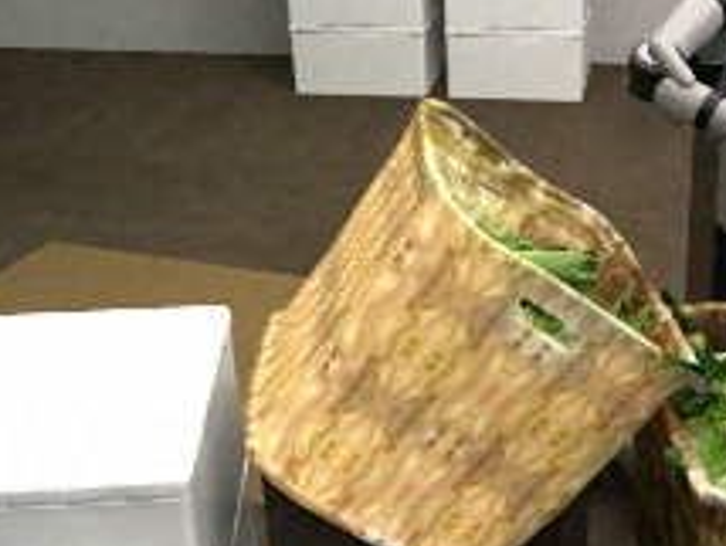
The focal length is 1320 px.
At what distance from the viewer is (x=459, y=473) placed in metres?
1.80

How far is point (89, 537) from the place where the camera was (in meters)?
1.92

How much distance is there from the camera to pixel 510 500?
5.953 ft

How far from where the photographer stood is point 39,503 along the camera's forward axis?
74.36 inches

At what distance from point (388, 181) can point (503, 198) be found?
1.103 feet

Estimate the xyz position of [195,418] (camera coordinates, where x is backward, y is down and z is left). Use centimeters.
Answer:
(-202.4, 22.0, 24.9)

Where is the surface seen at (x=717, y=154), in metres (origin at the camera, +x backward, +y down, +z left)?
(-2.511, -0.231, -0.682)

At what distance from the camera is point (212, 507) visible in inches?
81.47

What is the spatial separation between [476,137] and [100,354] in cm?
73.3

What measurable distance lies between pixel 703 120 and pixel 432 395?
24.47 inches

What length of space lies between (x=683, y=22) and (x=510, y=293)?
2.232 ft

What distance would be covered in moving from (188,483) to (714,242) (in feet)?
4.02

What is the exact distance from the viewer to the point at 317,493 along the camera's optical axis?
5.936 feet

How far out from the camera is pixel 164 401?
207.8cm

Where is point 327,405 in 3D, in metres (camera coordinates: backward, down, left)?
(-1.786, 0.178, 0.047)

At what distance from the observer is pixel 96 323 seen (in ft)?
7.70

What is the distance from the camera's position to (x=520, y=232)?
236.1 cm
